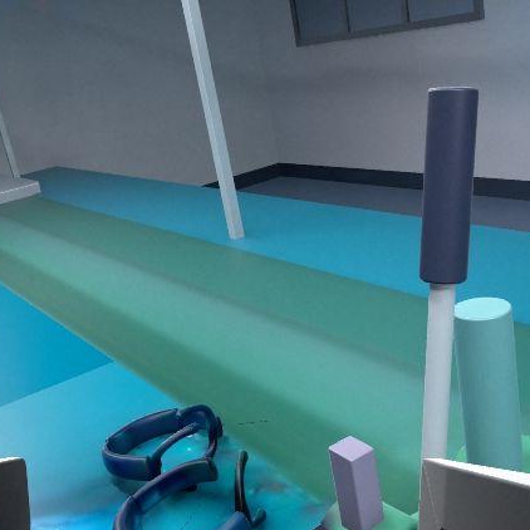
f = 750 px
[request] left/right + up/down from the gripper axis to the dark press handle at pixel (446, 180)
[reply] right by 0.086 m, then up by 0.039 m
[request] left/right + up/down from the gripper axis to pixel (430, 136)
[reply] right by 0.079 m, then up by 0.058 m
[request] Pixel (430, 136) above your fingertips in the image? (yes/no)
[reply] yes
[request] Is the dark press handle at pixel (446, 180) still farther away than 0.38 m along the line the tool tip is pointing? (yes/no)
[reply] no
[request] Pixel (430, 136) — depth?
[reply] 0.327 m
